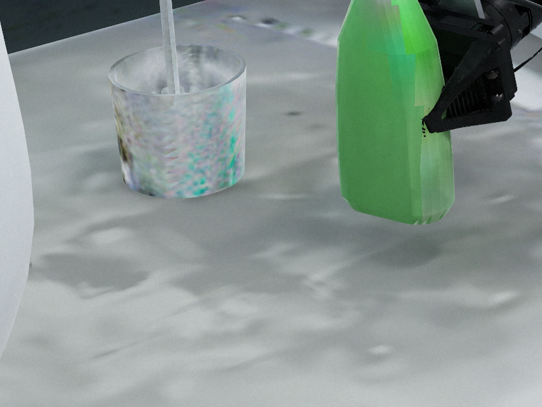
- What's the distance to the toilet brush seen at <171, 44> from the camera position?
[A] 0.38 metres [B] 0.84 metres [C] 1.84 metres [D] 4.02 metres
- [C] 1.84 metres
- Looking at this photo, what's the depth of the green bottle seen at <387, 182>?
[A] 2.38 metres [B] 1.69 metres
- [B] 1.69 metres
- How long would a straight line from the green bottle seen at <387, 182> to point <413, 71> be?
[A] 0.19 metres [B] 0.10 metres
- [B] 0.10 metres
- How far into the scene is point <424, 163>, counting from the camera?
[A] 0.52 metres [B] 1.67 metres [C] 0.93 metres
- [B] 1.67 metres
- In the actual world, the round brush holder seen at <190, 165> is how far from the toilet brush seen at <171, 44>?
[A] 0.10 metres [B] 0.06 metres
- [A] 0.10 metres
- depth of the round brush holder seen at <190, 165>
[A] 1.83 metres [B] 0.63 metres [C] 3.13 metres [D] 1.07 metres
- [A] 1.83 metres
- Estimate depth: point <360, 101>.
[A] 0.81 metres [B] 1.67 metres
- [B] 1.67 metres
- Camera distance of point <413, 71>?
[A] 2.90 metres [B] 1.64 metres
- [B] 1.64 metres
